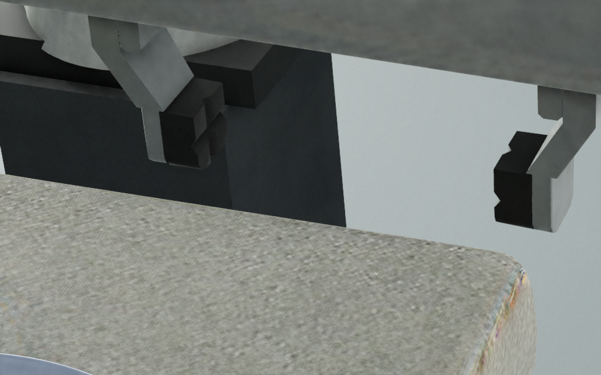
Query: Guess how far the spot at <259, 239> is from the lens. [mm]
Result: 834
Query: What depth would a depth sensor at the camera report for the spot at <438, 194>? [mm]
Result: 2259
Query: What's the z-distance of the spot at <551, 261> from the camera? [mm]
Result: 2144
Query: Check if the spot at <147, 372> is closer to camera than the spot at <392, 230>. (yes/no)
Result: yes
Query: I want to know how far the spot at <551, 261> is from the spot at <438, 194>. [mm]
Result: 167
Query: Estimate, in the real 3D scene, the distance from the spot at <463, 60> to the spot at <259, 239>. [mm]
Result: 342
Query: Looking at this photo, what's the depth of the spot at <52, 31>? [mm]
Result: 1177
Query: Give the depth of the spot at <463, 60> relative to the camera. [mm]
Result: 499
